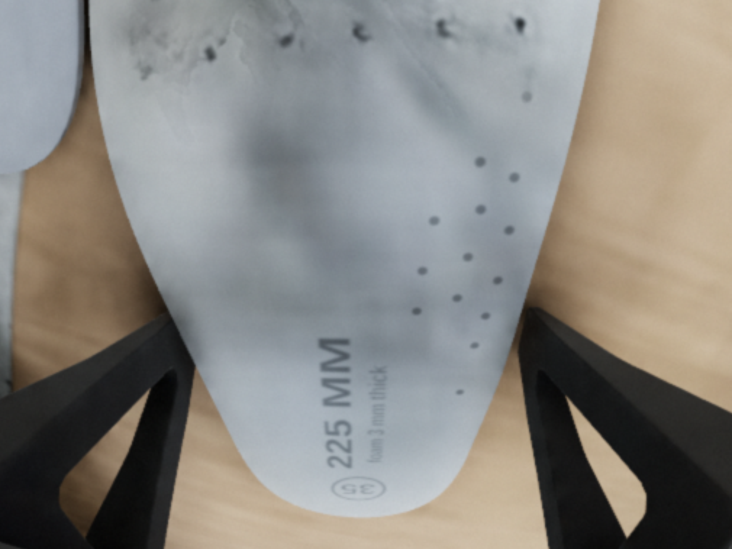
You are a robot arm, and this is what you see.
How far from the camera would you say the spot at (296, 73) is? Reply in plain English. 7.8 cm, roughly.
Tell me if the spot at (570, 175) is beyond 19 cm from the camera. No.
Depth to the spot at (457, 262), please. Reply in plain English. The depth is 9.8 cm.
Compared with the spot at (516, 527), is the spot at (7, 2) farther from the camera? No.
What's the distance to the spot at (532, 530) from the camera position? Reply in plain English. Maybe 18.2 cm.
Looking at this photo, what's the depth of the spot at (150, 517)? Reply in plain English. Looks like 9.4 cm.
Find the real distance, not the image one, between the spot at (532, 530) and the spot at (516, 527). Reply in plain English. My estimate is 0.8 cm.
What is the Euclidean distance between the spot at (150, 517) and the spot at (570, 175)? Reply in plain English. My estimate is 10.8 cm.
